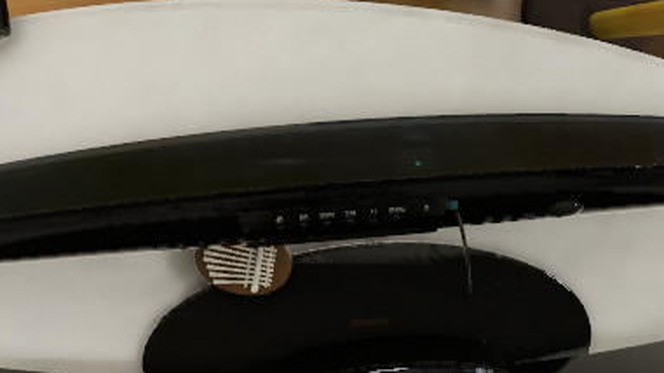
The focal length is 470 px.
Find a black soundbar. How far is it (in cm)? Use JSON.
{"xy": [176, 201], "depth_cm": 25.6}
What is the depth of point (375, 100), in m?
0.32
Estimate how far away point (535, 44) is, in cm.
30.4
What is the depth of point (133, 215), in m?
0.26
